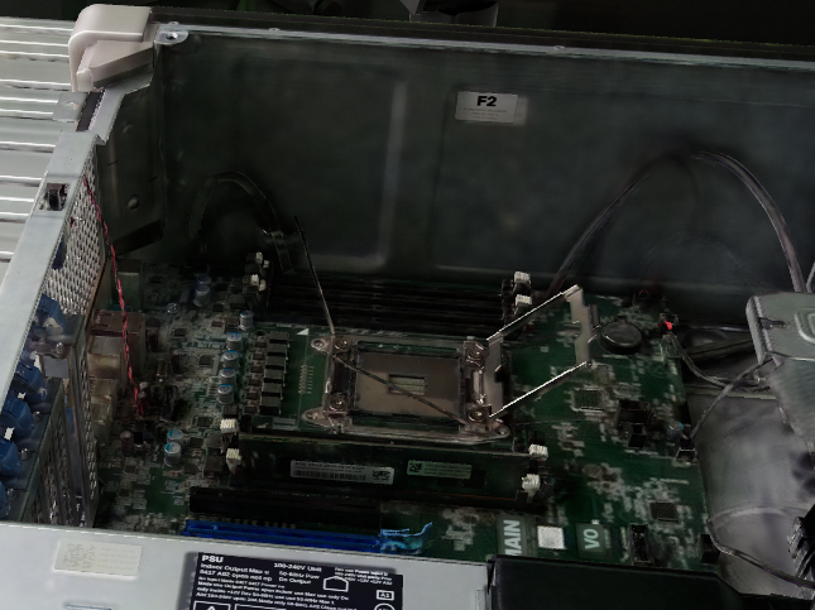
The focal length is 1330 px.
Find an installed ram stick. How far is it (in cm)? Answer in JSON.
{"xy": [349, 462], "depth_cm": 61.4}
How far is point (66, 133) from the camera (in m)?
0.576
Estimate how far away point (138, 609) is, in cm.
39.4
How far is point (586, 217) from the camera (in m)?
0.708
